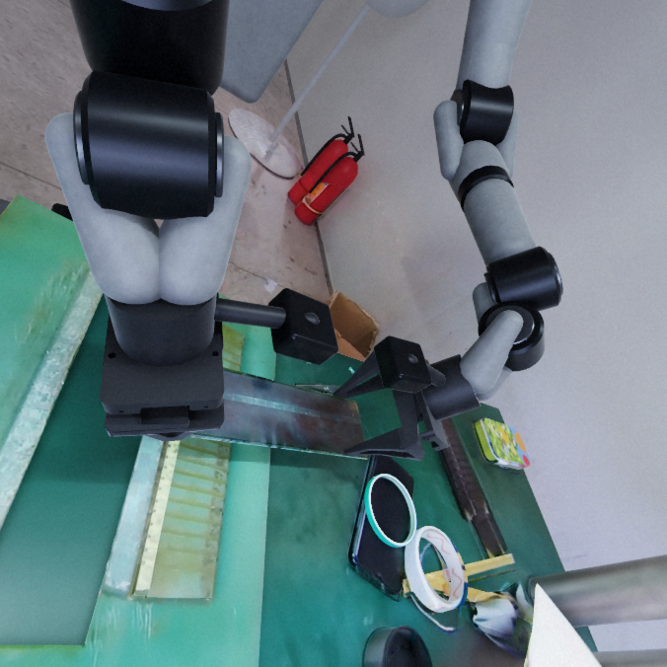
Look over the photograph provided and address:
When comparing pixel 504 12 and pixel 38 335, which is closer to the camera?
pixel 38 335

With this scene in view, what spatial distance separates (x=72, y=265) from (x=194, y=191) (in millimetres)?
277

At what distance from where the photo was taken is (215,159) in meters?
0.180

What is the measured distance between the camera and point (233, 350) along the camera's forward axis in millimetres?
456

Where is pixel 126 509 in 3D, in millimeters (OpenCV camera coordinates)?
(-158, 135, 304)

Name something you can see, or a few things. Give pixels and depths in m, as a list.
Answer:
- floral tin box (508,451): 0.756 m
- black phone (385,559): 0.440 m

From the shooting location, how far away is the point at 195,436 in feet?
1.042

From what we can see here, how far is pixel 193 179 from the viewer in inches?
6.84

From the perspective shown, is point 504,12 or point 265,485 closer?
point 265,485

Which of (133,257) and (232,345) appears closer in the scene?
(133,257)

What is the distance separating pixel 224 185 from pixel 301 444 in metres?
0.270

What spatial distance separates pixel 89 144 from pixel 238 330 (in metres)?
0.335

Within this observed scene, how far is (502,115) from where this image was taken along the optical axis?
1.770ft

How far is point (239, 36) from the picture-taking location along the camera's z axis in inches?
22.55

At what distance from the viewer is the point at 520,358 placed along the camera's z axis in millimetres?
391

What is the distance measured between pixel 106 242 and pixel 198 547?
0.254m

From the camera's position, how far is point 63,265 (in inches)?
14.82

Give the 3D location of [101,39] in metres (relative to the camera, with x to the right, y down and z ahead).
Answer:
(-0.093, -0.117, 0.165)
